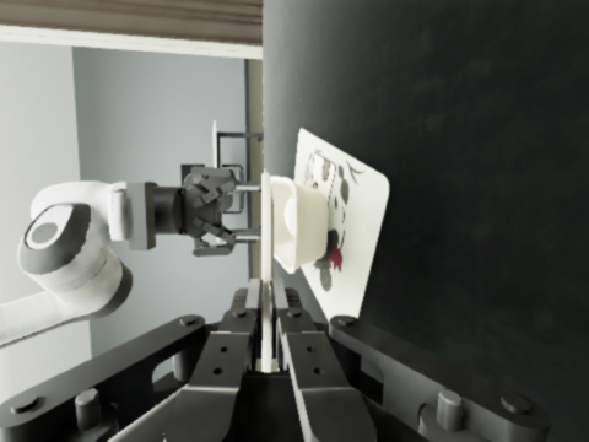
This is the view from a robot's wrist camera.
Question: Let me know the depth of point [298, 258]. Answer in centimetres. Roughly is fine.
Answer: 36 cm

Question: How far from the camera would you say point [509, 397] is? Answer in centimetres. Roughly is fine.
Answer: 8 cm

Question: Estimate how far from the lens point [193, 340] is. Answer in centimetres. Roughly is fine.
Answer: 10 cm

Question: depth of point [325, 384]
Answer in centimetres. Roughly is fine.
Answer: 7 cm

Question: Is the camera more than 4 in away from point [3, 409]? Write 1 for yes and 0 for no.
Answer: 0

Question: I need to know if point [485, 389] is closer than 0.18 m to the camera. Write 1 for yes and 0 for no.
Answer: 1

